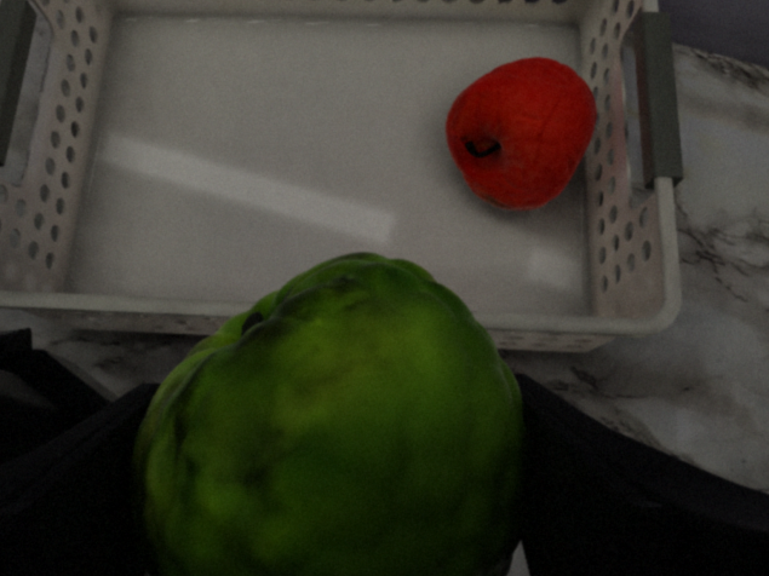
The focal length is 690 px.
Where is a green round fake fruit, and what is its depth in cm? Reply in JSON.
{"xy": [323, 506], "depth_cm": 9.7}
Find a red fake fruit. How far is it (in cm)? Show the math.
Pixel: (511, 134)
Opposite edges: (462, 175), (589, 87)
Apparent span = √((589 - 462)² + (175 - 87)²) = 155 px
True span ≈ 7.0 cm
Depth = focal length · true span / apparent span = 690 · 7.0 / 155 = 31.2 cm
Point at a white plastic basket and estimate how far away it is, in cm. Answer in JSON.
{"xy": [288, 101], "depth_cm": 38.3}
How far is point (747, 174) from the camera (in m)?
0.366
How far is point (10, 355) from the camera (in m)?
0.228
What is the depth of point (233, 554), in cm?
10.0
